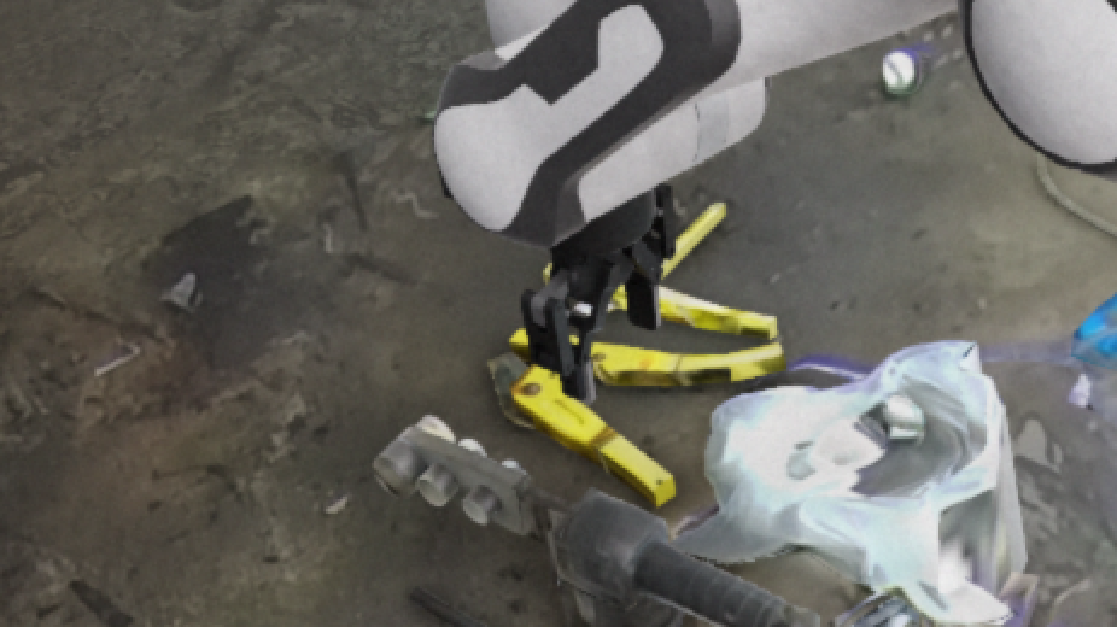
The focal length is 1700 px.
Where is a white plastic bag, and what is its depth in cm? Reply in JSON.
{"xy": [826, 464], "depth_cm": 125.0}
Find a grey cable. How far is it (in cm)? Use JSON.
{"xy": [1094, 223], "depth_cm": 141.9}
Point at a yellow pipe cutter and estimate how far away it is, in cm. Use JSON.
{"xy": [548, 411], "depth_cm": 132.0}
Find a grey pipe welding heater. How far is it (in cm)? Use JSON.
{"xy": [606, 618], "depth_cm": 114.7}
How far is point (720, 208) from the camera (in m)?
1.470
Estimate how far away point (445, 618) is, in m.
1.212
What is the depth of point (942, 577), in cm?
110.1
